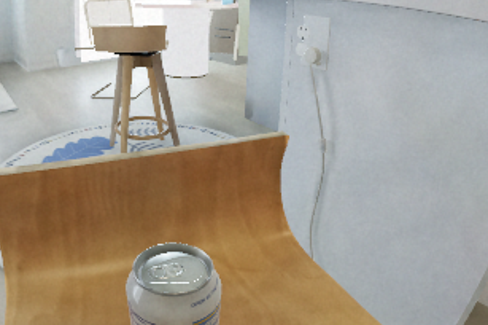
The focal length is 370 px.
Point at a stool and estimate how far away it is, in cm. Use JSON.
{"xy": [137, 43], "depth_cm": 166.8}
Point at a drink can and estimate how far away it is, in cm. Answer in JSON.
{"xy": [188, 322], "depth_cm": 21.0}
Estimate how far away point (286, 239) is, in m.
0.43
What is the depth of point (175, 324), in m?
0.21
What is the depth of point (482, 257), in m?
0.53
